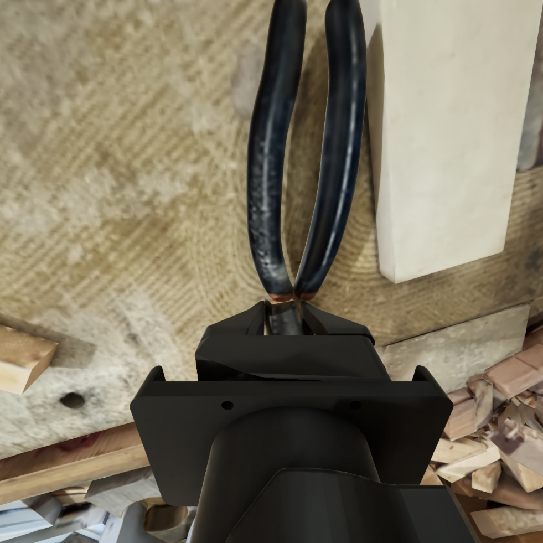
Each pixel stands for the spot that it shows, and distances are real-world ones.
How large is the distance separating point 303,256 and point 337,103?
83mm

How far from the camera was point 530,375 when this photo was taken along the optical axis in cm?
24.7

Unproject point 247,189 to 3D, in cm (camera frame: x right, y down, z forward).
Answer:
(-1.3, -4.5, 13.3)

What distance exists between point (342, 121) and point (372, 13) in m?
0.06

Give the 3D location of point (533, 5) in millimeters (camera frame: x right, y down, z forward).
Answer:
(140, -141, 127)

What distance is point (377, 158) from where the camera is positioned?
15.9 centimetres

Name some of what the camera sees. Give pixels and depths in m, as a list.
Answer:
- grooved bar offcut [542, 356]: 0.251 m
- cream slat offcut [489, 457]: 0.298 m

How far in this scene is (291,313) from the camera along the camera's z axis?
168 mm

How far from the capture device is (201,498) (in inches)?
2.63

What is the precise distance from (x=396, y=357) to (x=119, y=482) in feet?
1.08

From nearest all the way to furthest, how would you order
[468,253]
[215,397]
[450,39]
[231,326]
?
[215,397]
[231,326]
[450,39]
[468,253]

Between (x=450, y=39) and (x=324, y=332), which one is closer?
(x=324, y=332)

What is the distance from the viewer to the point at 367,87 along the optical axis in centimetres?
14.8

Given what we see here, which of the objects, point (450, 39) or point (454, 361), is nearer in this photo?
point (450, 39)

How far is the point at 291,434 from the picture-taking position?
6.7 cm

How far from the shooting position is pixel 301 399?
0.07m

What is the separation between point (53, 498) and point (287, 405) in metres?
0.41

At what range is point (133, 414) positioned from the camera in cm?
7.7
